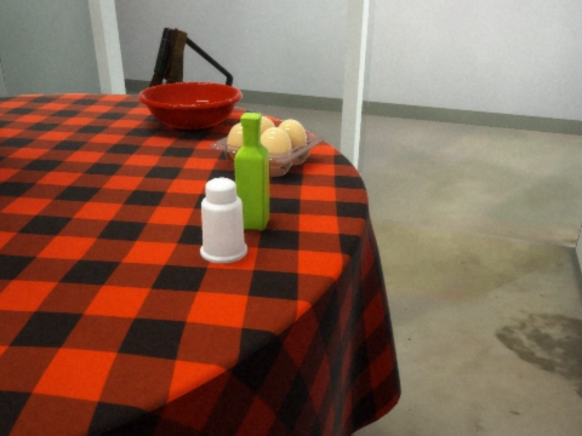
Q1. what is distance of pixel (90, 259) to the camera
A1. 49.8 cm

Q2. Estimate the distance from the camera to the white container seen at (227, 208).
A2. 47.5 cm

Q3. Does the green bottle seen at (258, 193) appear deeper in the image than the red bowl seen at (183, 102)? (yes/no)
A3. no

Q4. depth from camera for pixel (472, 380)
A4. 140.3 cm

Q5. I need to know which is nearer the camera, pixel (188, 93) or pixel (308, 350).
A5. pixel (308, 350)

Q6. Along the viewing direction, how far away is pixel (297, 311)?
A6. 43.0 cm

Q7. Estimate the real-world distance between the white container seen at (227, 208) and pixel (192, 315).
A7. 10.2 cm

